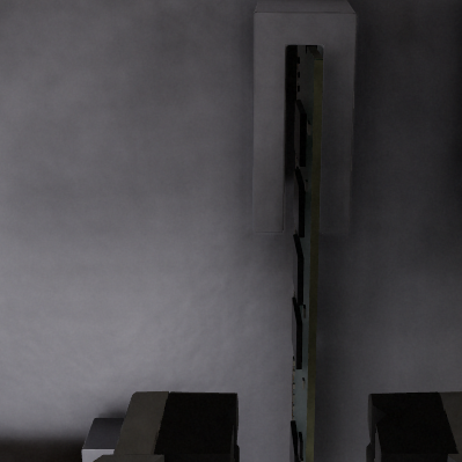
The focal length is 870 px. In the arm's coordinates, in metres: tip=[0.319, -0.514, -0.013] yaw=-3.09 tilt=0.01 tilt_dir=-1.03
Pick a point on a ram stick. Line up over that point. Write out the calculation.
Ram stick: at (303, 287)
Where the gripper would land: (301, 361)
Gap right in the image: about 0.000 m
Gap up in the image: about 0.014 m
Image right, in the arm's axes = (cos(yaw), sin(yaw)) = (cos(-3.09), sin(-3.09)) = (-0.999, -0.052)
Image up, in the arm's axes = (-sin(yaw), cos(yaw)) = (0.052, -0.999)
Move = gap right * image right + gap up * image up = 0.000 * (-0.999, -0.052) + 0.014 * (0.052, -0.999) = (0.001, -0.014) m
Target = tip + move = (0.319, -0.514) + (0.001, -0.014) = (0.320, -0.528) m
Distance to move = sqrt(0.001^2 + (-0.014)^2) = 0.014 m
Lined up before the move (within 0.02 m)? 0.014 < 0.02, so yes
